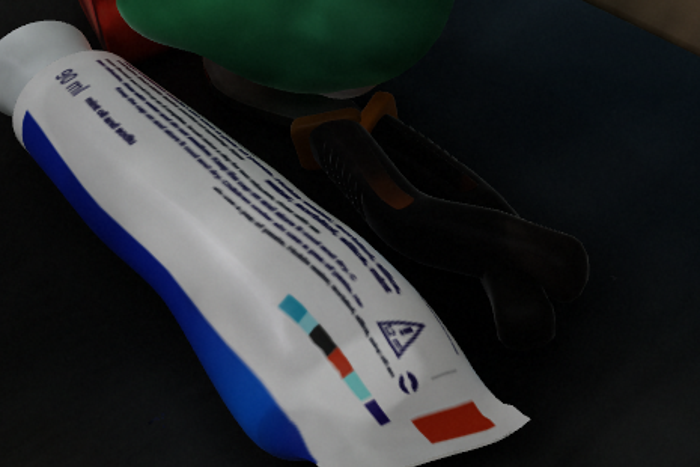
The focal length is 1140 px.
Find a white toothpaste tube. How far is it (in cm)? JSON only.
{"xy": [243, 258], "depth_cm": 23.7}
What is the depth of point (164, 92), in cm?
27.9
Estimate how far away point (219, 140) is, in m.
0.26
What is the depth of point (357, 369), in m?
0.22
